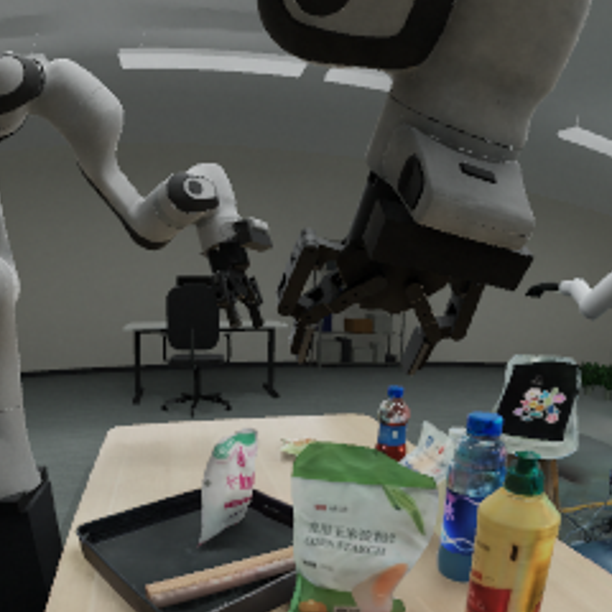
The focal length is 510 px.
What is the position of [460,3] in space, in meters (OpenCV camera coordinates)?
(0.069, -0.162, 0.230)

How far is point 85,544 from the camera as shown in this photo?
0.557 m

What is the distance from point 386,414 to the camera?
37.02 inches

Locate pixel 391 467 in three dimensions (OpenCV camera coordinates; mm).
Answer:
(81, 155, 469)

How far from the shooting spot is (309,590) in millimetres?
457

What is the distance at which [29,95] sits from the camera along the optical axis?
71.8 cm

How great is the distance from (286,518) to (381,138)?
1.814 ft

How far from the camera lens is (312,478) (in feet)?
1.519

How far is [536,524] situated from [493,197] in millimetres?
209

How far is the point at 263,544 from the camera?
2.043 feet

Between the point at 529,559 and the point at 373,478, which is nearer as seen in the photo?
the point at 529,559

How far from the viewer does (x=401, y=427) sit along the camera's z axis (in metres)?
0.941

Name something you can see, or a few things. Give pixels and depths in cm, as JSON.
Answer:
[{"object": "wooden rolling pin", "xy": [154, 592], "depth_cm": 46.0}]

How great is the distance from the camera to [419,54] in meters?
0.246

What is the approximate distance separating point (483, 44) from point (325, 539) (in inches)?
16.64

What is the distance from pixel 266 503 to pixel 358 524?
29.3cm
